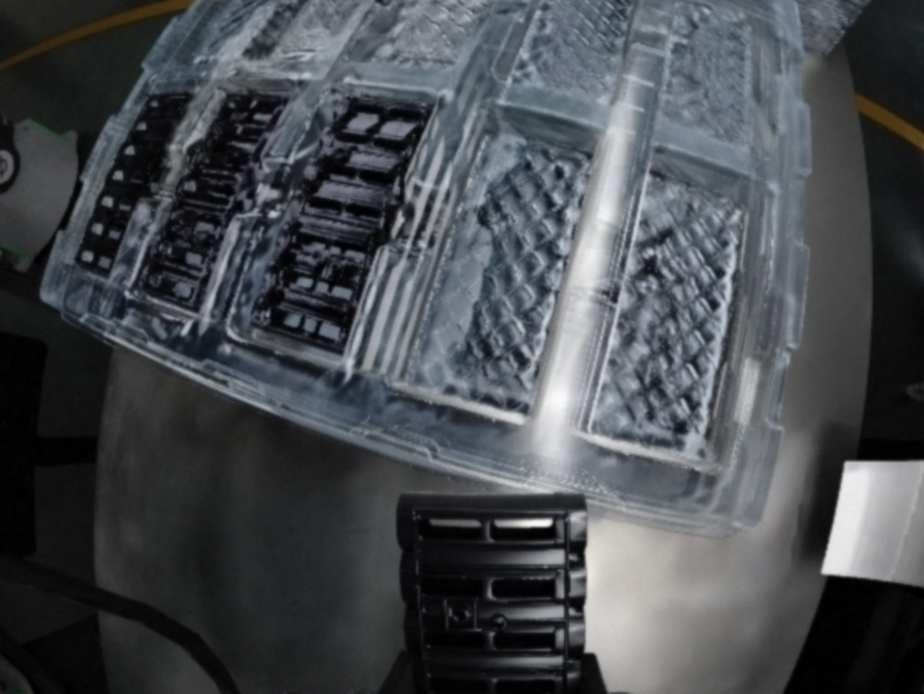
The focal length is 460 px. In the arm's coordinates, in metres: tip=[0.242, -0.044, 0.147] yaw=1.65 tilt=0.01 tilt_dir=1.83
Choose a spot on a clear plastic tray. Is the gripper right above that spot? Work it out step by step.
Clear plastic tray: pixel (561, 266)
Spot straight below the gripper: (507, 547)
Error right in the picture ~ 0.032 m
Error up in the picture ~ 0.180 m
Picture right, in the arm's axes = (cos(yaw), sin(yaw)) = (cos(1.65), sin(1.65)) = (-0.079, 0.997)
Picture up, in the arm's axes = (-sin(yaw), cos(yaw)) = (-0.997, -0.079)
Move = error right * picture right + error up * picture up = 0.032 * (-0.079, 0.997) + 0.180 * (-0.997, -0.079) = (-0.182, 0.018) m
New position = tip + move = (0.242, -0.044) + (-0.182, 0.018) = (0.060, -0.026) m
Length of the move = sqrt((-0.182)**2 + 0.018**2) = 0.183 m
Lined up (within 0.02 m)? 0.183 >= 0.02, so no
